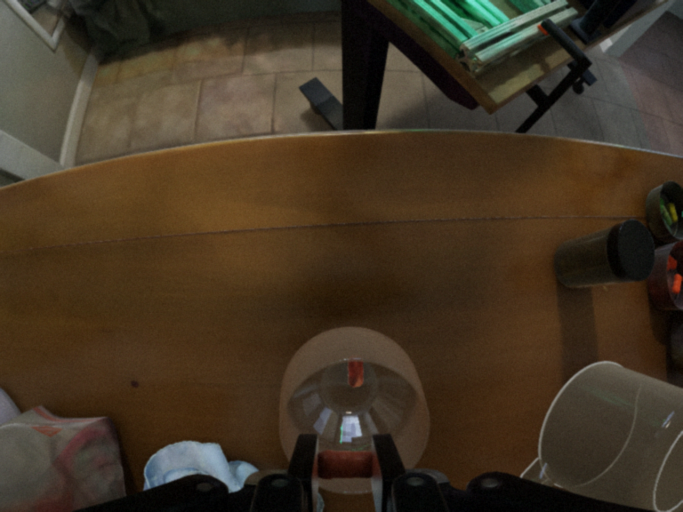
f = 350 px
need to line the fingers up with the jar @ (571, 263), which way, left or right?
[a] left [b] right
[b]

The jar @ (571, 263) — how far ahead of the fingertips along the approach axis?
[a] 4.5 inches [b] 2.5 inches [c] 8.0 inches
[a]

